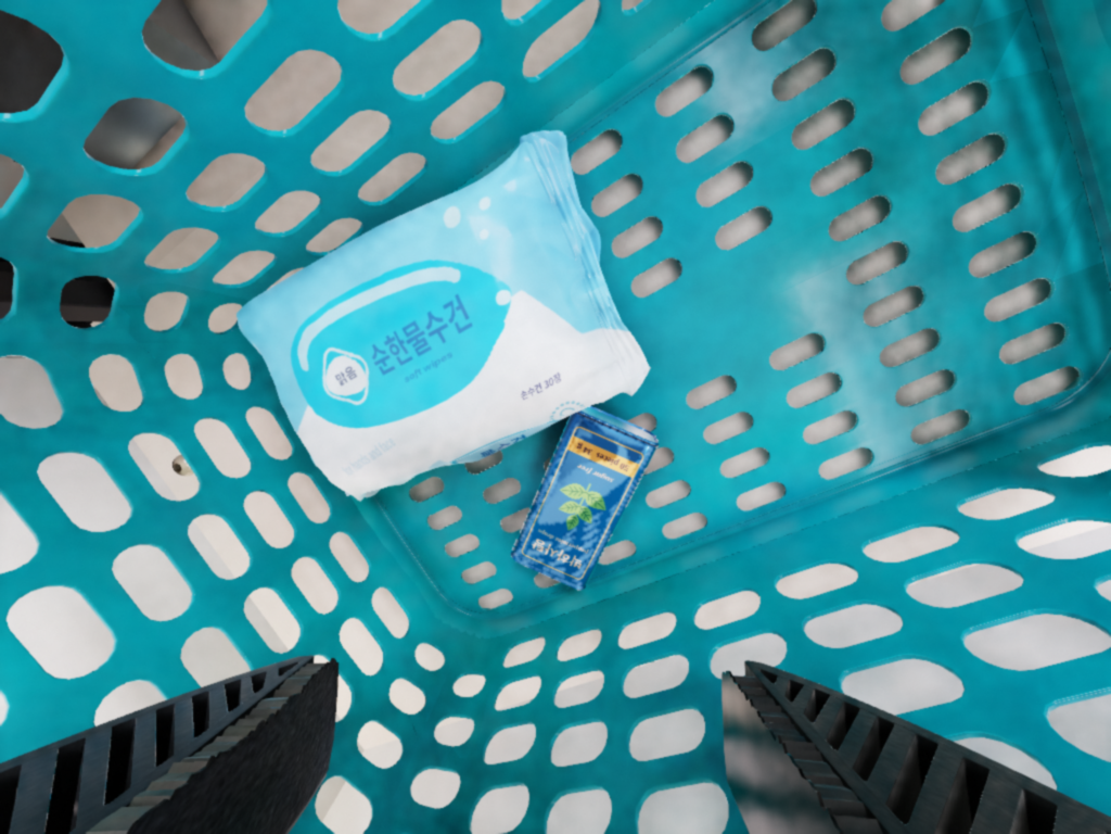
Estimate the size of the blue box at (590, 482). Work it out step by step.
True span: about 8.0 cm
Edges: (548, 576), (620, 418)
Span in pixels = sqrt((620 - 548)^2 + (576 - 418)^2) = 174 px
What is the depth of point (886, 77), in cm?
12.1
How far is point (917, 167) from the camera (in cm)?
12.6
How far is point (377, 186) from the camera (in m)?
0.158
